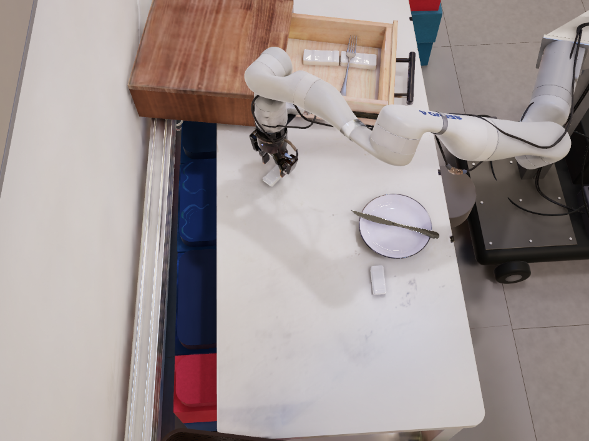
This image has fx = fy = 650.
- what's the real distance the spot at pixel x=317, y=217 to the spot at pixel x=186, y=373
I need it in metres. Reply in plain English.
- A straight line from the spot at pixel x=317, y=217 to the spot at pixel x=186, y=373 would be 0.53m long.
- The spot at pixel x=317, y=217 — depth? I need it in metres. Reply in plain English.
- Seen from the camera, the spot at pixel x=317, y=217 lies at a depth of 1.68m.
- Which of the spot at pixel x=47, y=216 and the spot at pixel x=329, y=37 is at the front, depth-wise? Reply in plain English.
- Weighing the spot at pixel x=47, y=216 against the spot at pixel x=329, y=37 for camera distance, the nearer is the spot at pixel x=47, y=216.
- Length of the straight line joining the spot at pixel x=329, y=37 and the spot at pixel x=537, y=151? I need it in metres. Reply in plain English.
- The distance of the spot at pixel x=329, y=37 from the spot at pixel x=537, y=151 is about 0.76m.
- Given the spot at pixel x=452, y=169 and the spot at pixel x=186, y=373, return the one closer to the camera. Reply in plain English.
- Comparing the spot at pixel x=452, y=169 with the spot at pixel x=186, y=373, the nearer to the camera is the spot at pixel x=452, y=169.
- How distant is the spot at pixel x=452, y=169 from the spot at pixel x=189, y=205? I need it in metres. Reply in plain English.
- Taking depth into account, the spot at pixel x=189, y=205 and the spot at pixel x=452, y=169 are 0.85m apart.
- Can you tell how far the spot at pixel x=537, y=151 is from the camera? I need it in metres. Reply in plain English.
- The spot at pixel x=537, y=151 appears at a camera distance of 1.39m.
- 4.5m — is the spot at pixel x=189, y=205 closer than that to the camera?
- yes
